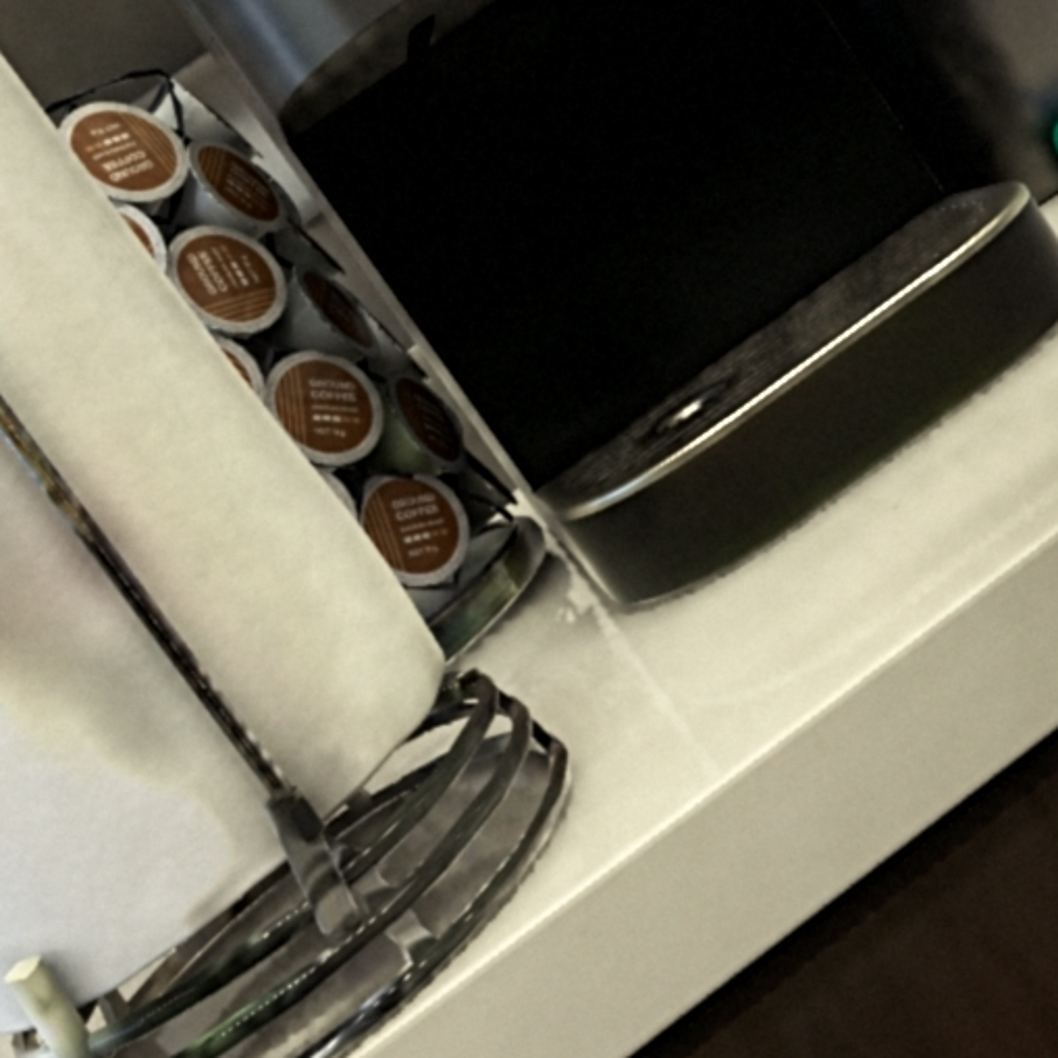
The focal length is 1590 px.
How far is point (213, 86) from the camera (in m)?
0.932
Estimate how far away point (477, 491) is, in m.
0.685
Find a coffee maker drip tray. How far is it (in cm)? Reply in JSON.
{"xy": [863, 356], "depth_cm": 50.5}
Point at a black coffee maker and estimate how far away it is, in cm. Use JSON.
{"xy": [560, 42], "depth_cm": 60.9}
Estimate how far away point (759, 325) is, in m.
0.623
